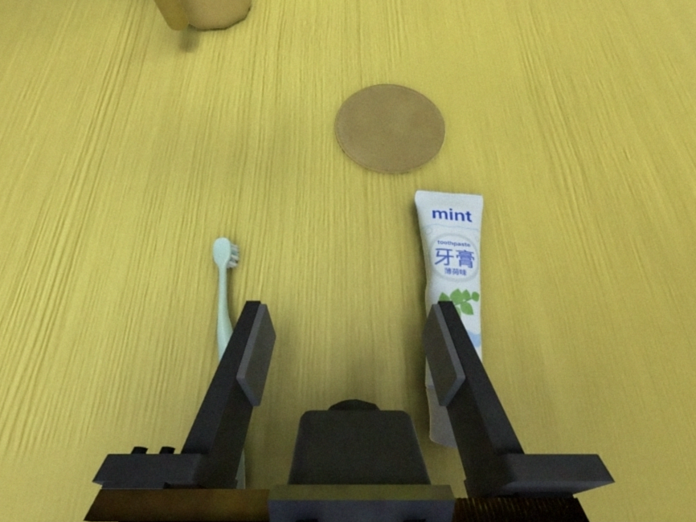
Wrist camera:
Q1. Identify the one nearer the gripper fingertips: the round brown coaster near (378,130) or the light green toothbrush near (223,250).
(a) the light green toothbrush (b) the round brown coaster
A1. (a)

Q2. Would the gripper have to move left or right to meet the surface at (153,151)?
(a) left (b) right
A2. (a)

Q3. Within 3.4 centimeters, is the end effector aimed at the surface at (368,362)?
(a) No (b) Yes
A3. (a)

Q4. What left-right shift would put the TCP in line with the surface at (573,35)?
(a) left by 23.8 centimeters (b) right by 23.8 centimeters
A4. (b)

